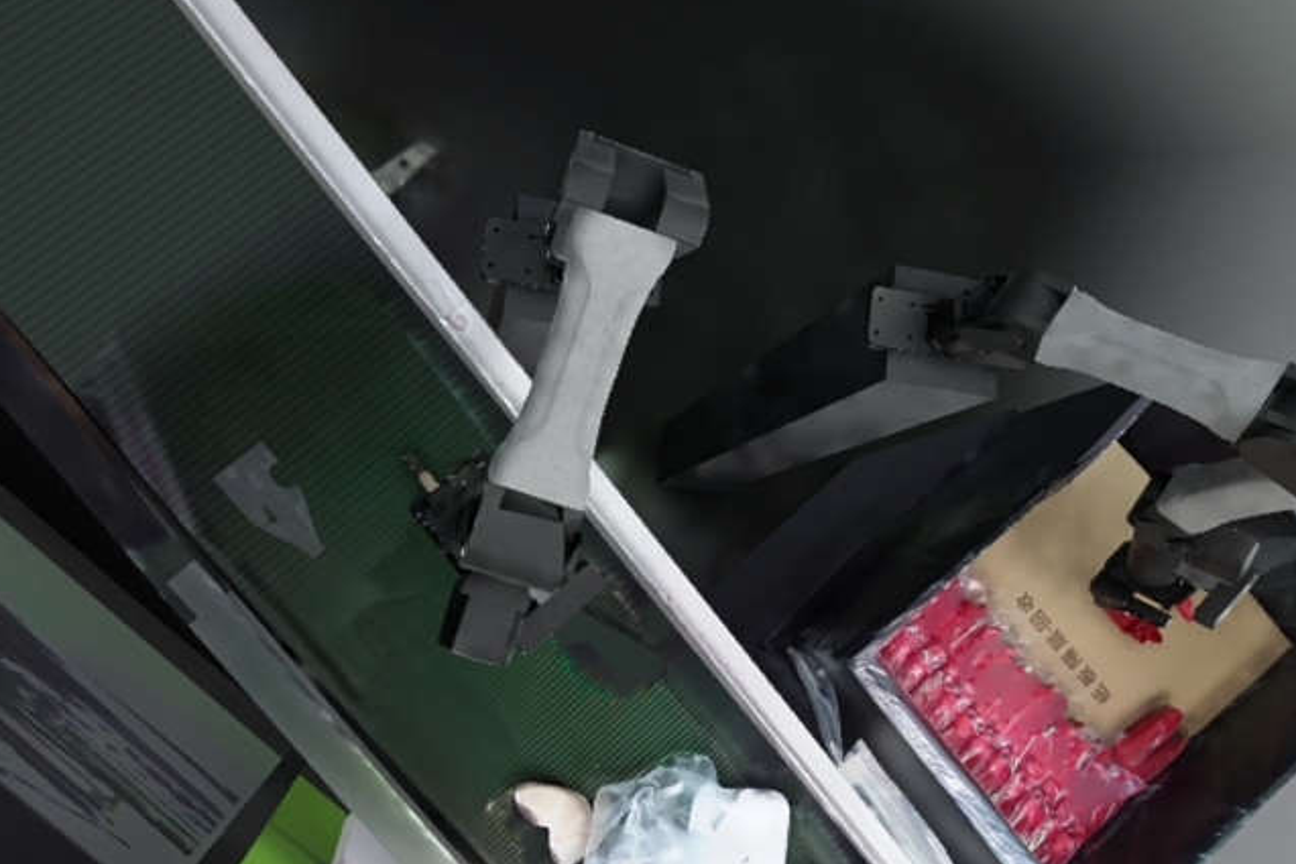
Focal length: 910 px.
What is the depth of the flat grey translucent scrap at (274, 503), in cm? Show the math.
Actual span ≈ 11.7 cm
Edge pixels: (236, 459), (318, 554)
Span in pixels = √((318 - 236)² + (554 - 459)²) = 125 px
Distance = focal length × actual span / span in pixels = 910 × 11.7 / 125 = 85.2 cm
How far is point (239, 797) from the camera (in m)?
0.907
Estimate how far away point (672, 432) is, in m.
1.989
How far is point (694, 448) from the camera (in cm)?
179.8
